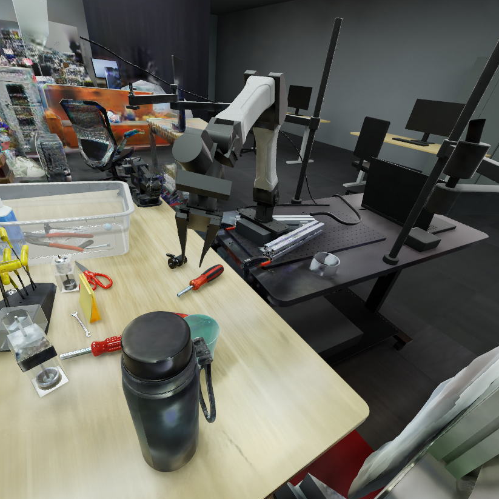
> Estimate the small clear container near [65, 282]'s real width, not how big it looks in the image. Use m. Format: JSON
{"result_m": 0.050}
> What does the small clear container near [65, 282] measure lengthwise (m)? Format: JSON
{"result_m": 0.092}
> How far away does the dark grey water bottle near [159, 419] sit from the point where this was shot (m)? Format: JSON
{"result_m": 0.279}
